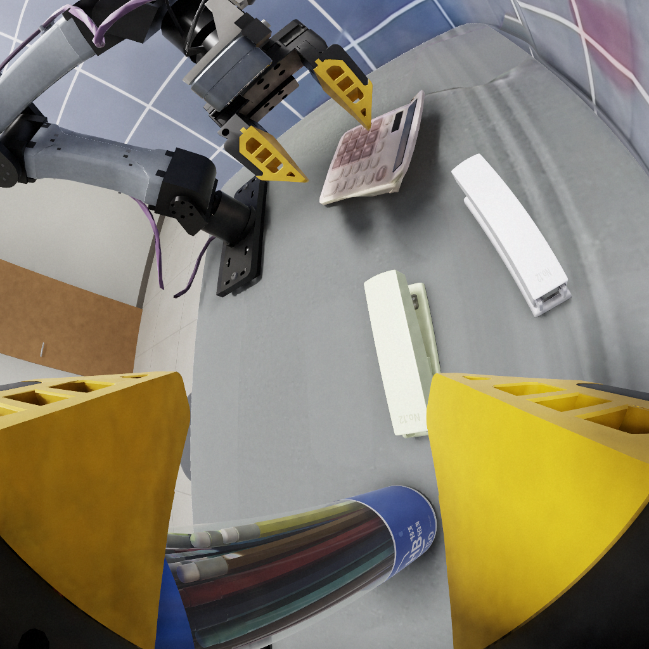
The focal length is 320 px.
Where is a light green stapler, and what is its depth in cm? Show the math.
Pixel: (391, 308)
Opposite edges: (391, 270), (423, 435)
Size in pixels = sqrt((423 - 391)**2 + (435 - 270)**2) = 168 px
Actual size ~ 11.4 cm
Depth = focal length * actual size / size in pixels = 320 * 11.4 / 168 = 21.7 cm
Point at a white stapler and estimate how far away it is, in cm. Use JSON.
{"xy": [508, 213], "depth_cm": 17.6}
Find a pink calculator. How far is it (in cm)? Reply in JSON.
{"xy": [384, 143], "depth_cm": 30.3}
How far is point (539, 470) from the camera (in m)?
0.028
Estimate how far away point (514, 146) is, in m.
0.224
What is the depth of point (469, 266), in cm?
23.2
